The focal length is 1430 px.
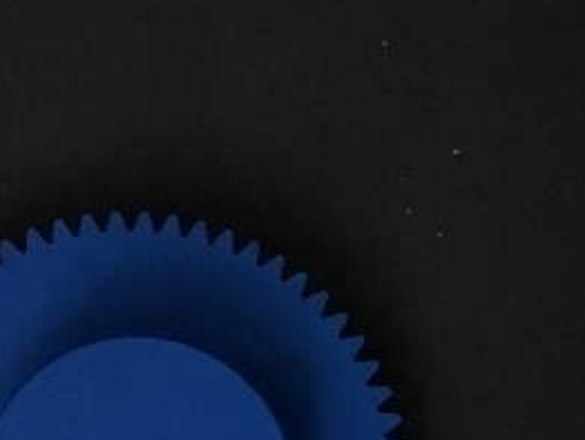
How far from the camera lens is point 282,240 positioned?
0.569ft

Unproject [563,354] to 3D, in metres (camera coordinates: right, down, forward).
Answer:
(0.032, 0.016, 0.177)

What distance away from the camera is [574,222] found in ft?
0.591

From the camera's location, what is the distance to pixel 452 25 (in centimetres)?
18.2

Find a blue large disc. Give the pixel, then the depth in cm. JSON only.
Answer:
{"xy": [23, 354], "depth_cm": 15.6}

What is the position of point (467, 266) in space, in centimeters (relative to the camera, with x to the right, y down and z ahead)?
(2.1, 0.6, 17.7)

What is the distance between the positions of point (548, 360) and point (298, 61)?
4.7cm

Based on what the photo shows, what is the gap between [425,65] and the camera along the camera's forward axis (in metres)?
0.180

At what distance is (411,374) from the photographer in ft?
0.569

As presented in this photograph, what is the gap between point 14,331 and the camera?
0.512 ft

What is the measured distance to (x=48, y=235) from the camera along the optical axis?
16.8cm

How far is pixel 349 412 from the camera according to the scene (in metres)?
0.161
